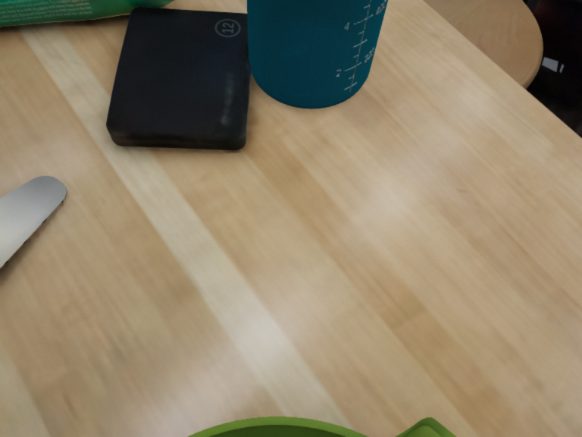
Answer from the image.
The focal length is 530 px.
[request] The black rectangular slab @ column 173, row 70 is how far from the camera?
[reply] 37.6 cm
[request] Find the distance between the surface at column 89, row 190 and the camera.
[reply] 35.1 cm
[request] I'd like to know the distance between the surface at column 495, row 335 and the black rectangular slab @ column 173, row 70.
[reply] 27.5 cm
[request] Find which of the surface at column 64, row 403 and the surface at column 250, row 159 lies farther from the camera.
[reply] The surface at column 250, row 159
[request] How far off is the surface at column 388, row 77 from whoever took this picture?
[reply] 40.7 cm
[request] For the surface at column 495, row 335 and the surface at column 542, row 159, which is farther from the camera?
[reply] The surface at column 542, row 159
[request] How far from the surface at column 388, row 77 is the surface at column 64, row 403?
[reply] 30.9 cm
